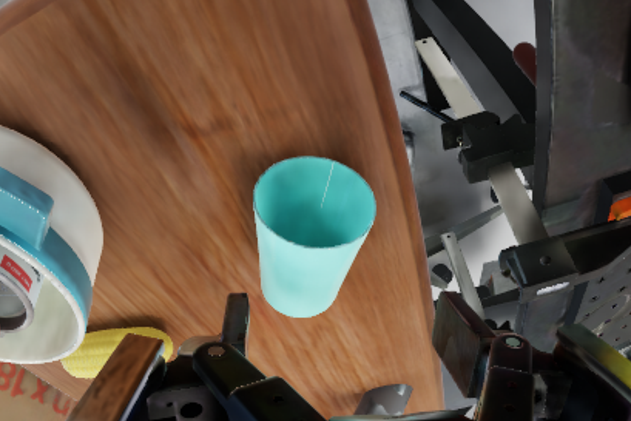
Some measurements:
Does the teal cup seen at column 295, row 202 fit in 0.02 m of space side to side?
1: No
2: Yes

1

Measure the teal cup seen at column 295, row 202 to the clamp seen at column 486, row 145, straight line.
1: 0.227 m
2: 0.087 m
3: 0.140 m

3

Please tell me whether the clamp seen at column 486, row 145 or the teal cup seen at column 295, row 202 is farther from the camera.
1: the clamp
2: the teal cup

1

